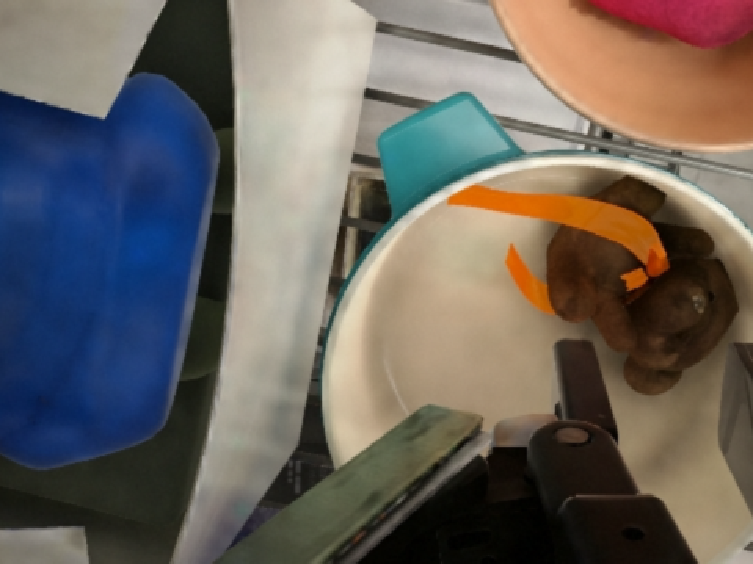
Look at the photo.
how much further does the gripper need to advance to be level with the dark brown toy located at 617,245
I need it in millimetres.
90 millimetres.
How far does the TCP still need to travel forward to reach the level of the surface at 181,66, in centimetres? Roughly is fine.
4 centimetres.
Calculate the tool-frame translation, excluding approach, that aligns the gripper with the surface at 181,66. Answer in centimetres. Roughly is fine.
10 centimetres left / 6 centimetres up.
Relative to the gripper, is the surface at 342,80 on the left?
Yep.
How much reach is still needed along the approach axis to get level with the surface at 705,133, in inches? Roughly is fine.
3 inches.
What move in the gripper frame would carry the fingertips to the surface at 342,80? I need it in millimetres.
70 millimetres left / 51 millimetres up / 74 millimetres forward.
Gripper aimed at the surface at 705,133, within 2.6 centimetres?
Nope.
